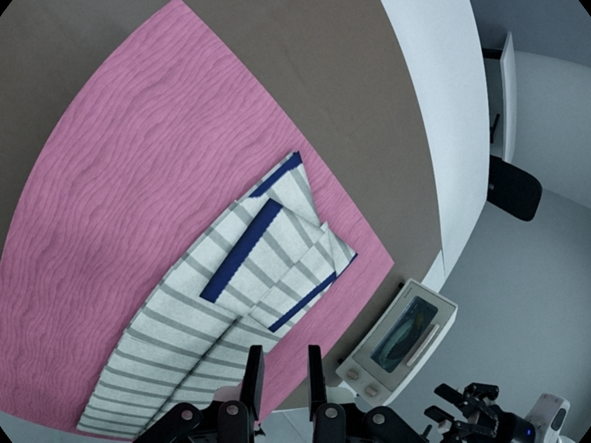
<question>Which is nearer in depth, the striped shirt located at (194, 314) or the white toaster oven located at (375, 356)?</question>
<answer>striped shirt</answer>
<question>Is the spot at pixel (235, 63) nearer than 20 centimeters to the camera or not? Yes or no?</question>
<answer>yes</answer>
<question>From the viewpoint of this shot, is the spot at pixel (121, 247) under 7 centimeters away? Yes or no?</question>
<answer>no</answer>
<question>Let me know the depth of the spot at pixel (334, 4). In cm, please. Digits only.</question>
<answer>25.3</answer>
